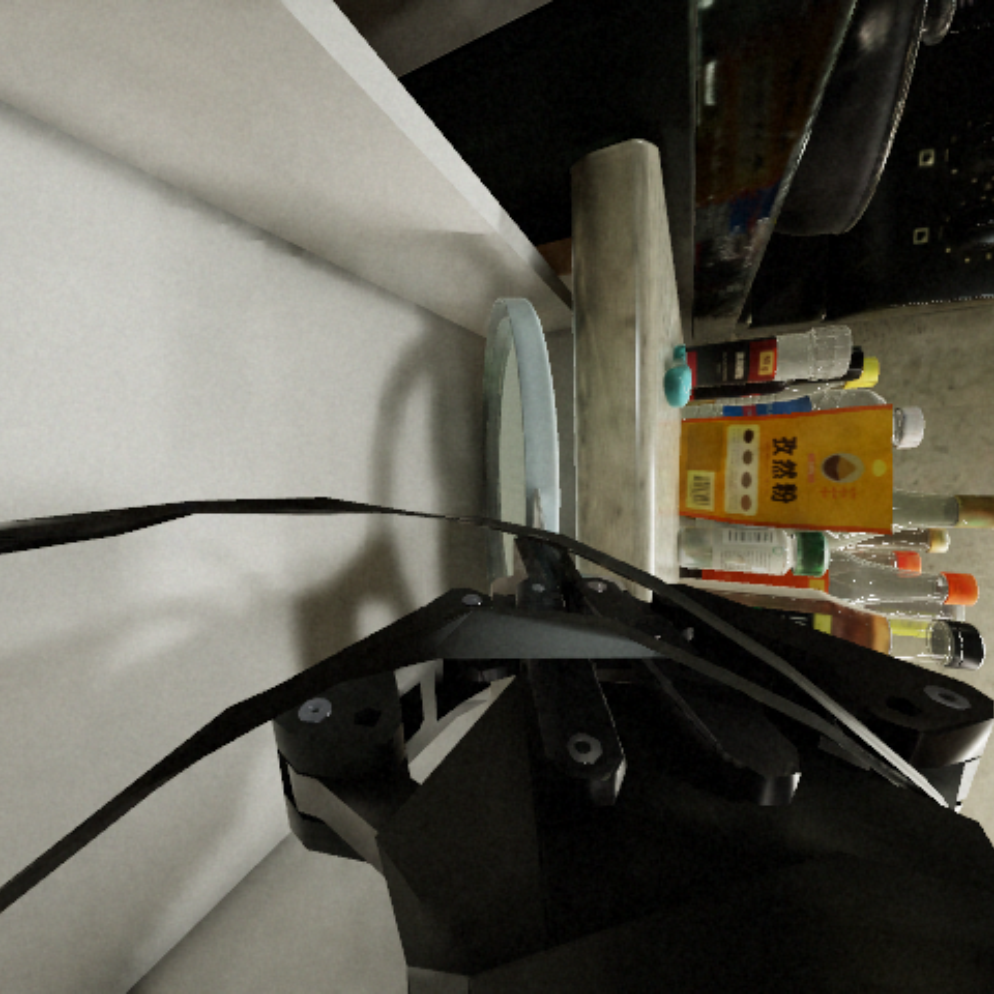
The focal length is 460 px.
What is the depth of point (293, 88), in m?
0.109
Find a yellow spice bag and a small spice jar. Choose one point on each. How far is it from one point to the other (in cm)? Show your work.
Yellow spice bag: at (848, 452), depth: about 42.5 cm
Small spice jar: at (723, 547), depth: about 42.5 cm
Difference across the image: about 14.3 cm
Depth difference = 42.5 - 42.5 = 0.0 cm
Total distance = sqrt(difference across the image^2 + depth difference^2) = sqrt(14.3^2 + 0.0^2) = 14.3 cm
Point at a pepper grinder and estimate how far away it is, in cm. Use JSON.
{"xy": [777, 357], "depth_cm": 44.8}
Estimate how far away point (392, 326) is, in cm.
25.0
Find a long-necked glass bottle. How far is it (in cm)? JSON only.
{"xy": [980, 510], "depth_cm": 40.9}
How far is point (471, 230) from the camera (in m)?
0.184
